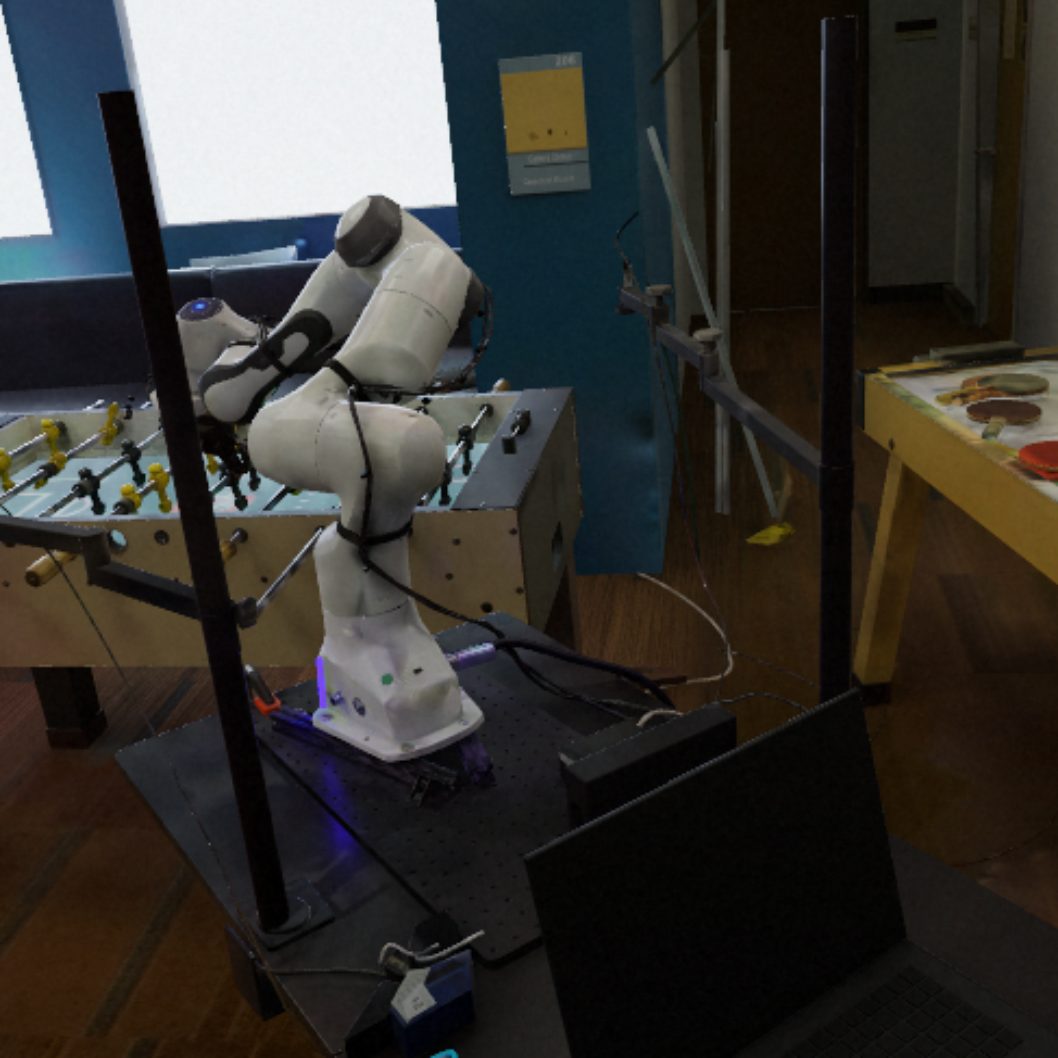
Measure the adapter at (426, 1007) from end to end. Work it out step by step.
Real span: about 7.5 cm
Opposite edges: (391, 1021), (474, 990)
Apparent span = sqrt((474 - 391)^2 + (1021 - 990)^2) = 89 px
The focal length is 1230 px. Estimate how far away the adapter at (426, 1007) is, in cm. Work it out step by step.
Distance from the camera = focal length * real span / apparent span = 1230 * 7.5 / 89 = 103.7 cm
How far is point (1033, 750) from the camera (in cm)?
274.9
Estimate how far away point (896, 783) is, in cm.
268.2
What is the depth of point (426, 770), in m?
1.42
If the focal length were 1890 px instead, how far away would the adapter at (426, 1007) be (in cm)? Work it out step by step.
Distance from the camera = focal length * real span / apparent span = 1890 * 7.5 / 89 = 159.3 cm
